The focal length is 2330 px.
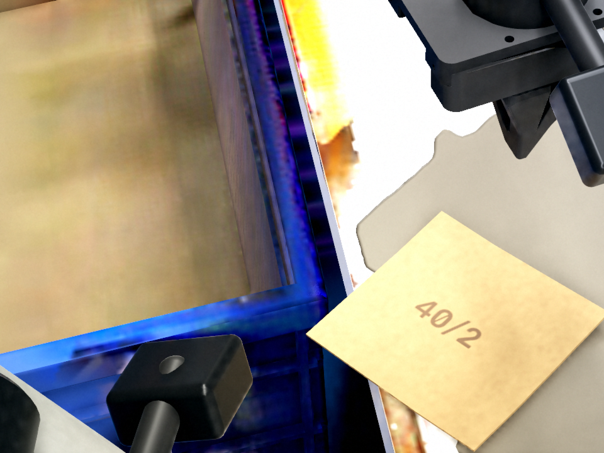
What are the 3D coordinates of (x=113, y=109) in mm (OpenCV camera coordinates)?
(-184, -115, 2278)

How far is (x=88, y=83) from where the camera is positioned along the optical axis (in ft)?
7.555

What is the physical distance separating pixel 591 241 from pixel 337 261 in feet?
3.508

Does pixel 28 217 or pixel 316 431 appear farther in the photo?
pixel 28 217

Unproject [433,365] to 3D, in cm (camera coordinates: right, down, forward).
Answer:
(6.0, 6.4, 106.6)

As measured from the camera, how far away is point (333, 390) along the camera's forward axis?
2.066 m

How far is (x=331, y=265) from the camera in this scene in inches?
85.06

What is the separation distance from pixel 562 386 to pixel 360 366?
0.094 meters

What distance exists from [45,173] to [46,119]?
72mm

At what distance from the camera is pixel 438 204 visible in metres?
1.131

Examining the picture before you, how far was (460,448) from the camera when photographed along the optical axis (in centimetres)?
103.7

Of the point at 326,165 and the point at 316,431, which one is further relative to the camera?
the point at 316,431

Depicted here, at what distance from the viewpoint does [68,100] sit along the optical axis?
90.10 inches

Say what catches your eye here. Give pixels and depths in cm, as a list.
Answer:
- brown paper slip (443, 330): 107.8 cm

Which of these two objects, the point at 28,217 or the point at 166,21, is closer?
the point at 28,217

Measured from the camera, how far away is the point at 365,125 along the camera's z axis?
1174 mm

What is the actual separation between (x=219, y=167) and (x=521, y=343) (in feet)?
3.858

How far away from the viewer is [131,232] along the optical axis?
2172mm
